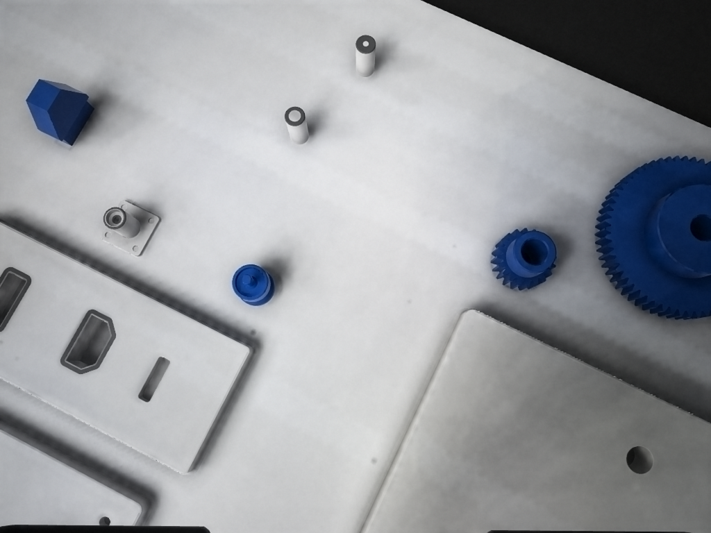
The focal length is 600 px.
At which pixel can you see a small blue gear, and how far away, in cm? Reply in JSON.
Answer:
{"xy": [511, 250], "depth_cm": 21.4}

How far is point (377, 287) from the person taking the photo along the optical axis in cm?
23.0

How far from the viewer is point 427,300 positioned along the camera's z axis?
230mm

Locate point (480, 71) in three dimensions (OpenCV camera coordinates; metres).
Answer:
(0.051, -0.081, 0.246)

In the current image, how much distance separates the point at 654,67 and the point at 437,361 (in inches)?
6.16

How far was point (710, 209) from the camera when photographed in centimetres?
21.4

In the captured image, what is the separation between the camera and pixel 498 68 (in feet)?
0.807

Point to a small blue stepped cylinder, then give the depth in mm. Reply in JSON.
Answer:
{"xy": [249, 280], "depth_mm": 209}

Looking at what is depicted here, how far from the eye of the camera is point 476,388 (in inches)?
8.28

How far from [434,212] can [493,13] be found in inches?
3.74

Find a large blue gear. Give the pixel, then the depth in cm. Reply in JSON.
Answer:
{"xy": [675, 273], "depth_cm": 21.9}

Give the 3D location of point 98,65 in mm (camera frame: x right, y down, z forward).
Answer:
(-107, -83, 247)

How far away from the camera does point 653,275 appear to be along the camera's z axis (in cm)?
22.1

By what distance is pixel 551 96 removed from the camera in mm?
244

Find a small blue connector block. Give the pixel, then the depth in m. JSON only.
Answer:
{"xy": [50, 114], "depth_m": 0.218}

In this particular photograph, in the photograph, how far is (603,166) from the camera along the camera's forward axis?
0.239m

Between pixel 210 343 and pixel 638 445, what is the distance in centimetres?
15.5

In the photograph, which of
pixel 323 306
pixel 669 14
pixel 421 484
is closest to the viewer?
pixel 421 484

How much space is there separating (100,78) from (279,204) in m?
0.092

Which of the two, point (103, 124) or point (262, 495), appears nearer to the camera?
point (262, 495)
